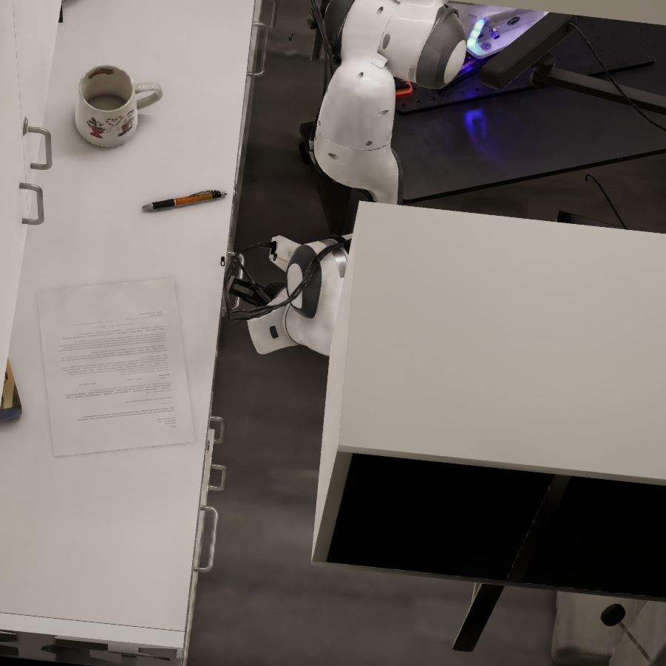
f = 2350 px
Of point (639, 279) and the white mug at (112, 126), the lower depth value goes to point (639, 279).
Of point (556, 167) and point (523, 237), the lower depth value goes to point (523, 237).
Of point (425, 417) and point (112, 420), the lower depth value goes to point (425, 417).
The camera sees point (597, 562) at a depth of two hundred ninety centimetres.
Point (655, 110) has a depth from the camera of three hundred thirty centimetres.
Straight-line distance, the white mug at (112, 126) to point (639, 279): one hundred twenty-seven centimetres.
